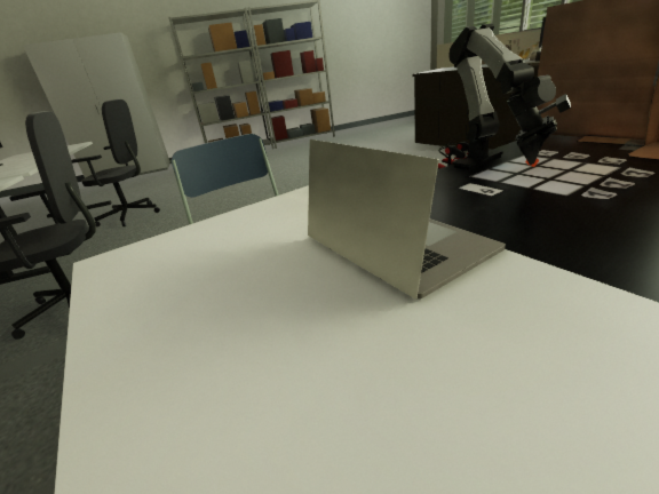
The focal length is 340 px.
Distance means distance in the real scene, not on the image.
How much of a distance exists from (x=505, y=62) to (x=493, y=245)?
632mm

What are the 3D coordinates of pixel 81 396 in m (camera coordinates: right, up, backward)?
(-0.365, -0.219, -0.485)

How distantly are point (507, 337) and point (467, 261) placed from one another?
19.1 cm

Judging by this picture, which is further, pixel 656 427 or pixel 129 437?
pixel 129 437

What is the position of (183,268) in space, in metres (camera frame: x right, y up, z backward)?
(-0.350, -0.050, -0.797)

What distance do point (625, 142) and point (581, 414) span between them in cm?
124.8

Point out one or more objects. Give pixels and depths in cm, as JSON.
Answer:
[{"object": "laptop", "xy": [402, 244], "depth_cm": 58.3}]

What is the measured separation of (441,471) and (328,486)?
0.374ft

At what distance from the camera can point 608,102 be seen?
1.249 metres

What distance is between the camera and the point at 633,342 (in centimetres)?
46.5

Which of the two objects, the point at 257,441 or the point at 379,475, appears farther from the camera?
the point at 257,441

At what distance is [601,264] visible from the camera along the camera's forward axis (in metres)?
0.640

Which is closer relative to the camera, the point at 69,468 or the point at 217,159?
the point at 69,468

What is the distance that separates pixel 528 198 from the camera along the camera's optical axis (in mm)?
934

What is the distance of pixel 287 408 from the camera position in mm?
431

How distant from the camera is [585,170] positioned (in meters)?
1.055

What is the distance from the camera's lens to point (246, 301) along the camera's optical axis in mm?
647

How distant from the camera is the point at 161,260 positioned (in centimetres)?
84.9
